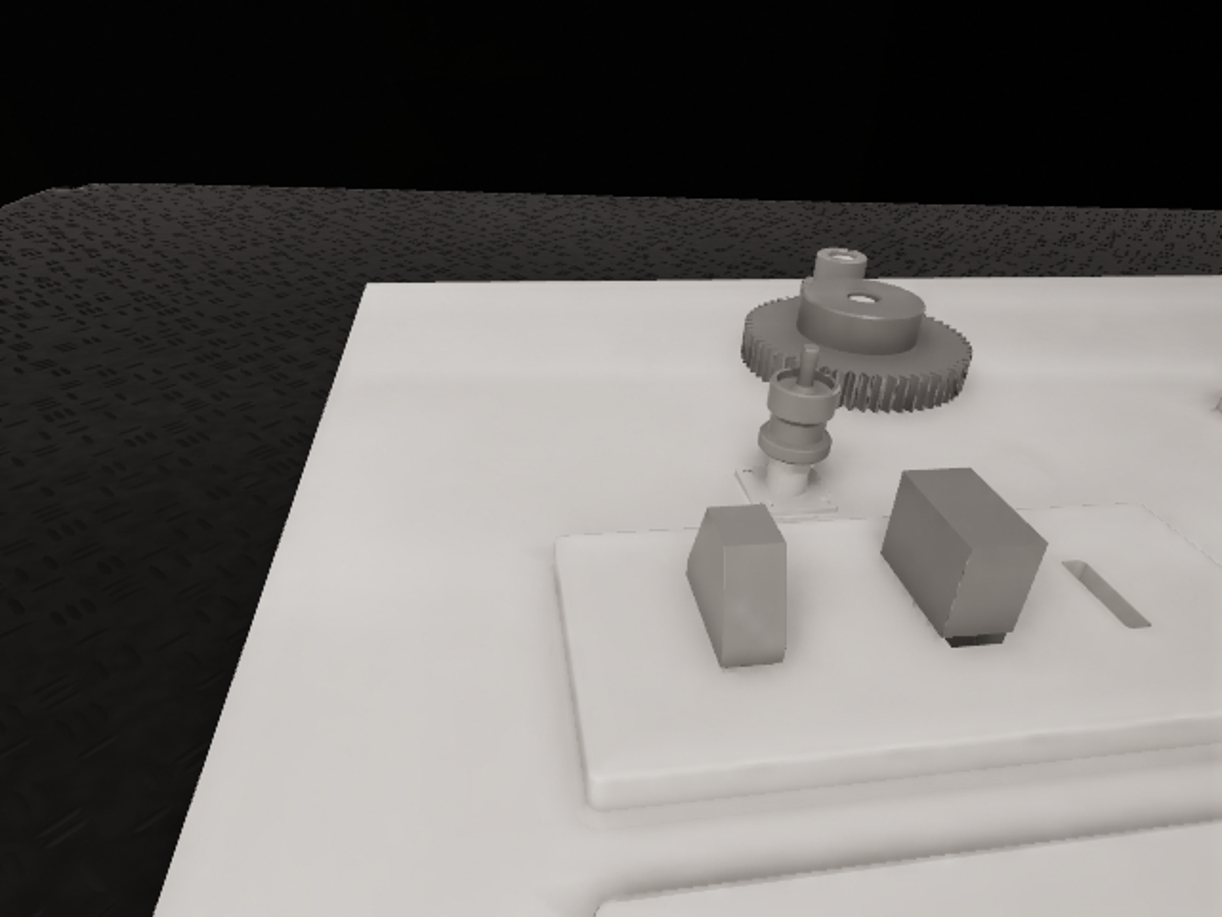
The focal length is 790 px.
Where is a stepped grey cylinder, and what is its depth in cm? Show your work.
Position in the image: (799, 400)
Opposite edges: (791, 463), (809, 344)
Size in the image = √((809 - 791)² + (463 - 344)²) = 120 px
Actual size ≈ 2.3 cm
Depth = focal length · actual size / size in the image = 790 · 2.3 / 120 = 15.1 cm
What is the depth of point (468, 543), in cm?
14.8
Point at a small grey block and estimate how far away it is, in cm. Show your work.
Position in the image: (993, 572)
Opposite edges: (911, 597), (1007, 502)
Size in the image = √((1007 - 911)² + (597 - 502)²) = 135 px
Actual size ≈ 2.1 cm
Depth = focal length · actual size / size in the image = 790 · 2.1 / 135 = 12.3 cm
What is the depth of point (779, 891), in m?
0.085
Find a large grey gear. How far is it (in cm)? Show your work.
Position in the image: (896, 369)
Opposite edges: (744, 325), (969, 363)
Size in the image = √((969 - 744)² + (363 - 325)²) = 228 px
Actual size ≈ 6.0 cm
Depth = focal length · actual size / size in the image = 790 · 6.0 / 228 = 20.8 cm
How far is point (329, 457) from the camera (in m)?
0.173
